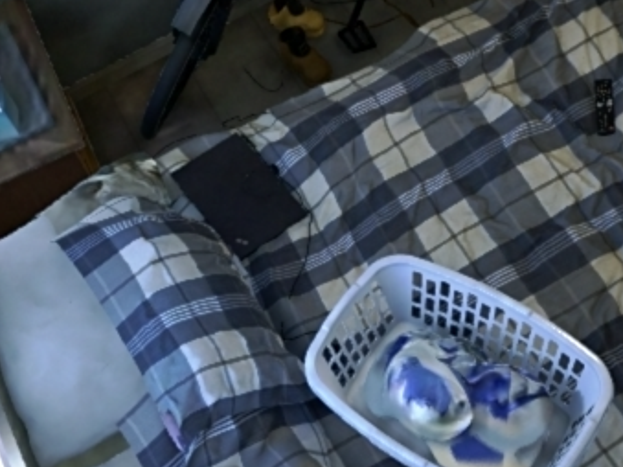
Q: Estimate the camera's range to the white laundry basket located at 397,282. (in m)
A: 2.47
Q: What's the distance to the spot at pixel 70,6 from the camera position in m?
A: 3.51
Q: what's the real distance the spot at pixel 565,269 to the white laundry basket located at 397,282
(in m)
A: 0.42
Q: The spot at pixel 414,263 from the spot at pixel 335,186, distance in m?
A: 0.44
Q: Which of the two, the spot at pixel 414,263 or the spot at pixel 434,146, is further from the camera?
A: spot at pixel 434,146
